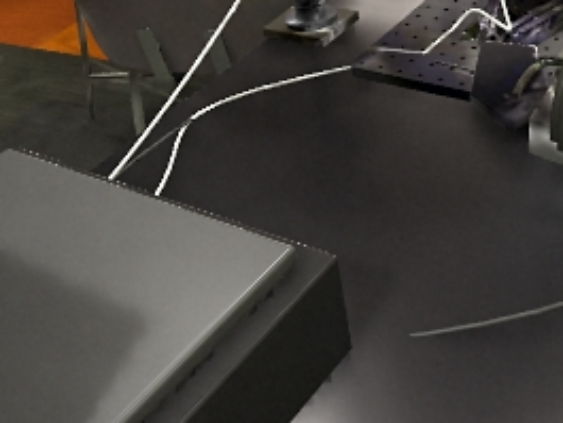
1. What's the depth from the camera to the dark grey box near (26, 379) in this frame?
It's 20.5 in away.
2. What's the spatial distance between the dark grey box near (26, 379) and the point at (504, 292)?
14.4 in or so.
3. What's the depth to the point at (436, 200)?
Its depth is about 30.5 in.
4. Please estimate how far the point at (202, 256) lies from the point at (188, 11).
~39.3 in
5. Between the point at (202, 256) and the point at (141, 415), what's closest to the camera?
Going with the point at (141, 415).
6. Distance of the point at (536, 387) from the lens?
About 23.1 in.
